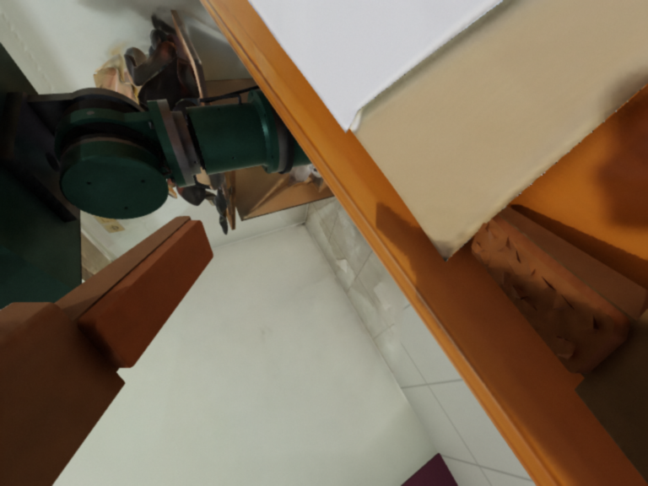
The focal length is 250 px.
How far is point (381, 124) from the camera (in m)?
0.084
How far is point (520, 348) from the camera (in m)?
0.080
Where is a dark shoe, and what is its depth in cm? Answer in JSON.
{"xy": [197, 193], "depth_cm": 114.5}
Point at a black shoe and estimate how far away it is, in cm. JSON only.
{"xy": [177, 70], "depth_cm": 80.0}
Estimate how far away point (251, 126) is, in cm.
38.1
